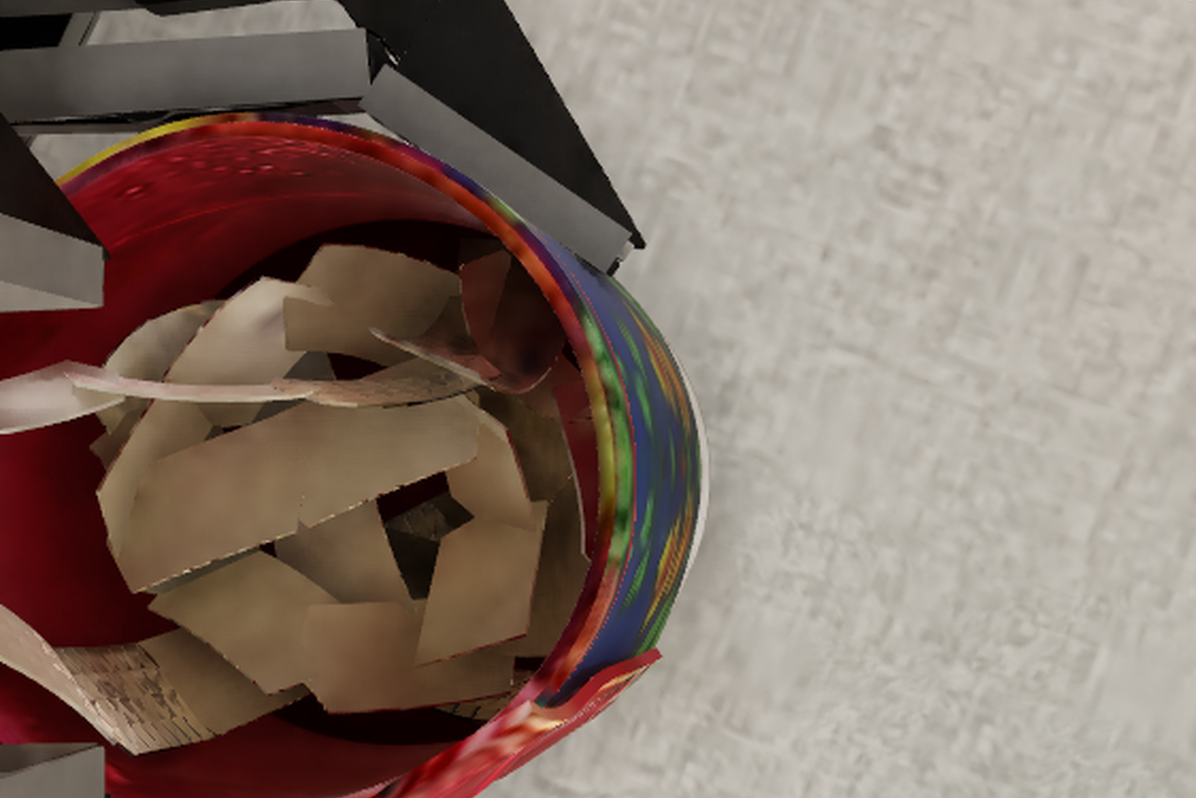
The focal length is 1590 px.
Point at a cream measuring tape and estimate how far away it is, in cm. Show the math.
Position in the image: (333, 575)
Edges: (272, 279), (312, 693)
Apparent size = sqrt((312 - 272)**2 + (693 - 279)**2) = 416 px
Real size ~ 5.2 cm
Distance from the camera = focal length * real size / apparent size = 1590 * 5.2 / 416 = 19.9 cm
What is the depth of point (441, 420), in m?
0.19
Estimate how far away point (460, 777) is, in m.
0.17
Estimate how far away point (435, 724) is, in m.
0.22
